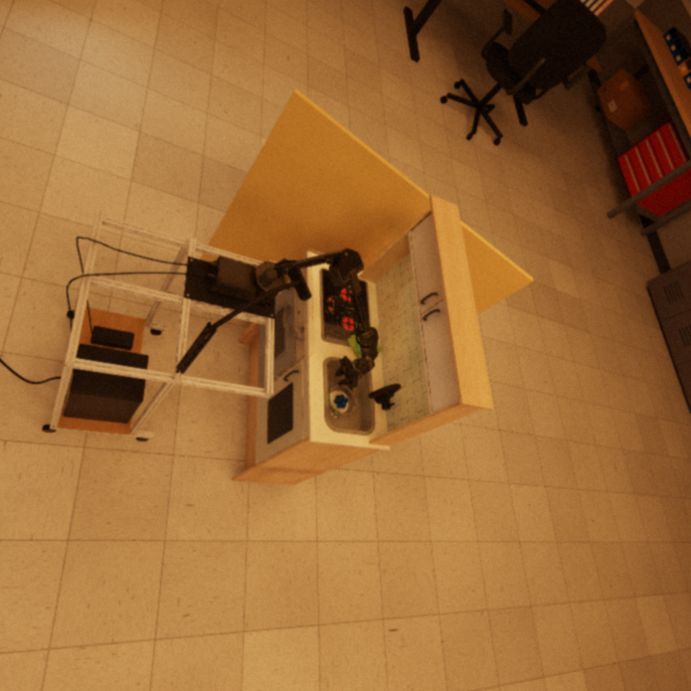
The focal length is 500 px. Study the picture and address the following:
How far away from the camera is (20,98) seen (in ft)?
6.938

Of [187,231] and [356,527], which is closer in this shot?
[356,527]

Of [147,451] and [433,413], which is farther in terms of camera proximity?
[147,451]

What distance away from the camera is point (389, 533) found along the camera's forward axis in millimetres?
2220

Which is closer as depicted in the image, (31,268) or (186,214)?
(31,268)

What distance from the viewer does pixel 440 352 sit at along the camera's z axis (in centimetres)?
132.2

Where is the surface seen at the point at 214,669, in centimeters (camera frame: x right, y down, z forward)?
(-44.4, 109.7, 164.8)

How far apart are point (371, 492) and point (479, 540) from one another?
2.209 feet

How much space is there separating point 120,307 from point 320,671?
159.8 centimetres

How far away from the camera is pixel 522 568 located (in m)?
2.556

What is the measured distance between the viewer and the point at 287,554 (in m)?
1.938

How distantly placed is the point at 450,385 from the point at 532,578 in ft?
6.064

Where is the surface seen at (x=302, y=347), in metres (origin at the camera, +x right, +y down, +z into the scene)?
(-0.138, 0.007, 1.604)

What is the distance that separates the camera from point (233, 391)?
55.18 inches

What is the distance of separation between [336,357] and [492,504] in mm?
1546

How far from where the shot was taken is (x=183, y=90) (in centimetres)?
262.9

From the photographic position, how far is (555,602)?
2.583 metres
